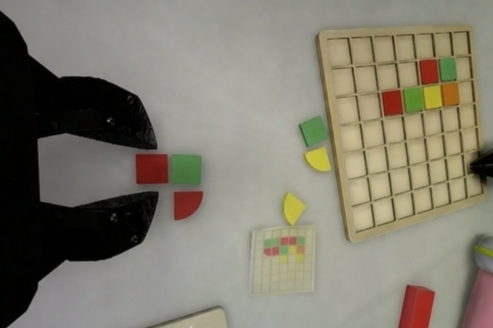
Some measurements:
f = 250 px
<question>What is the forward (approach-axis) distance from the jaw tips to the wooden grid board seen at (386, 174)? Round it. Spell it out.</question>
<answer>Ten centimetres.</answer>
<question>quick check: the pattern card seen at (286, 267) left or right of the tool tip</question>
<answer>Right.</answer>
<question>How much space is there between your fingertips and the red block seen at (420, 311)? Round it. Spell it out.</question>
<answer>Thirty-three centimetres.</answer>
<question>How far off are the gripper fingertips from the spot at (272, 264)? Round it. Spell it out.</question>
<answer>Fourteen centimetres.</answer>
<question>How much lateral travel brings the tool tip in line with the wooden grid board seen at (386, 174)? Round it. Spell it out.</question>
<answer>Right twenty-two centimetres.</answer>
<question>Depth of the pattern card seen at (286, 267) from the viewer? Round it. Spell it out.</question>
<answer>Twenty-five centimetres.</answer>
